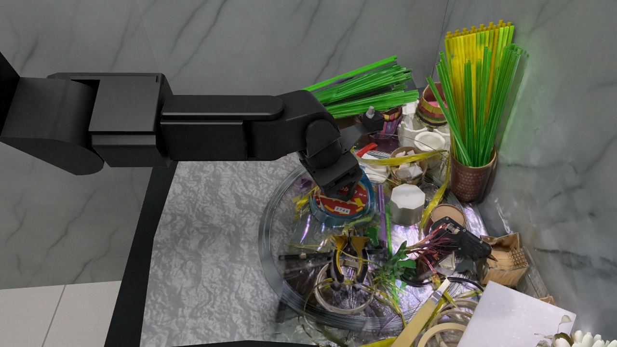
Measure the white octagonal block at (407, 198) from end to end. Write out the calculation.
Actual size ≈ 6.8 cm
Edges: (402, 224), (410, 184)
Size in pixels = √((410 - 402)² + (224 - 184)²) = 41 px
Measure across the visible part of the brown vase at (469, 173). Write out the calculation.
Actual size ≈ 6.1 cm
Edges: (450, 174), (489, 173)
Size in pixels = √((489 - 450)² + (174 - 173)²) = 39 px
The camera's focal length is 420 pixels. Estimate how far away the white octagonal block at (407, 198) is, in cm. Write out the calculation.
Distance from the camera = focal length × actual size / size in pixels = 420 × 6.8 / 41 = 69.7 cm
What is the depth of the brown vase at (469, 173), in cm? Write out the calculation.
Distance from the camera = focal length × actual size / size in pixels = 420 × 6.1 / 39 = 65.7 cm
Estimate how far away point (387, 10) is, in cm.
83.7
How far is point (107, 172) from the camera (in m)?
1.096
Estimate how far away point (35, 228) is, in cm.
123.3
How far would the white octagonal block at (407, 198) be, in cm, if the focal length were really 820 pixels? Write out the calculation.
Distance from the camera = focal length × actual size / size in pixels = 820 × 6.8 / 41 = 136.0 cm
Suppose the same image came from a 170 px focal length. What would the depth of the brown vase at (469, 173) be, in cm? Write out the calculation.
Distance from the camera = focal length × actual size / size in pixels = 170 × 6.1 / 39 = 26.6 cm
